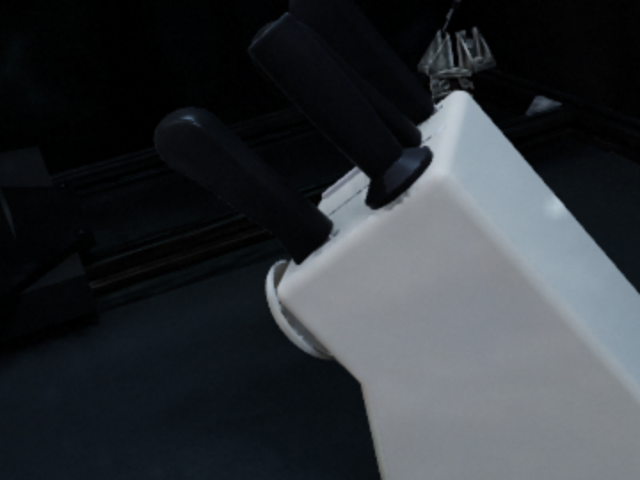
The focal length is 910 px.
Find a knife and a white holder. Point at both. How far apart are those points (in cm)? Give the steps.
Knife: at (269, 207), depth ≈ 25.7 cm
White holder: at (543, 320), depth ≈ 25.8 cm
Offset across the image ≈ 8.4 cm
Depth offset = 25.8 − 25.7 = 0.1 cm
Total distance = √(offset across the image² + depth offset²) = √(8.4² + 0.1²) = 8.4 cm
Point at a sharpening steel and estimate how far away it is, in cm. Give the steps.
Location: (272, 52)
Opposite edges: (259, 38), (409, 188)
Span in the image = √((409 − 259)² + (188 − 38)²) = 212 px
True span ≈ 5.4 cm
Depth = focal length × true span / span in the image = 910 × 5.4 / 212 = 23.2 cm
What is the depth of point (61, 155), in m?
0.680
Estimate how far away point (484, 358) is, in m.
0.266
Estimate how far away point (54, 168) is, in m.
0.684
